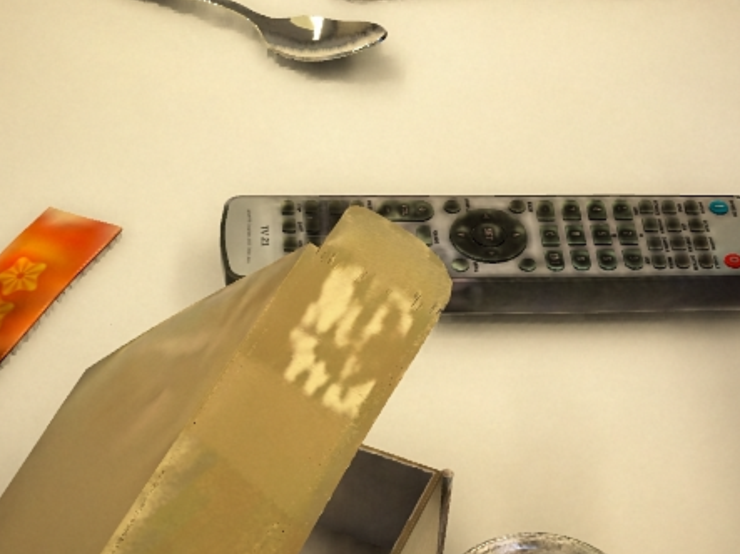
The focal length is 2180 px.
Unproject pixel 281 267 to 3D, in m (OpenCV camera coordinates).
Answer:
(-0.026, -0.003, 0.639)

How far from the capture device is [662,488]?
74.9cm

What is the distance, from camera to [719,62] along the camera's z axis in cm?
94.0

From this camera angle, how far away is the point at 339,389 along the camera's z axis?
1.984ft

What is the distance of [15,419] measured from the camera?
764 mm

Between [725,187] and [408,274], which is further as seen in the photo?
[725,187]

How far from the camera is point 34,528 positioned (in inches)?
24.26

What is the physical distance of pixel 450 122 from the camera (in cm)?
90.1

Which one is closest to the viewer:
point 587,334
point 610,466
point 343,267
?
point 343,267

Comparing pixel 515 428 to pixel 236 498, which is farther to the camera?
pixel 515 428

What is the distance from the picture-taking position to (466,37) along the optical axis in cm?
94.8

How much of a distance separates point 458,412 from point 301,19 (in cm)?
24.2

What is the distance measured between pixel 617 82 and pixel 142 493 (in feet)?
1.392

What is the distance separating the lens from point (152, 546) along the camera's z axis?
55.0cm

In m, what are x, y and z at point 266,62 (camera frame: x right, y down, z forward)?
(-0.044, -0.091, 0.929)

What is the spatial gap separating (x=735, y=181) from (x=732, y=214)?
5.2 cm

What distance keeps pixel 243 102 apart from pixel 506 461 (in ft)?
0.745
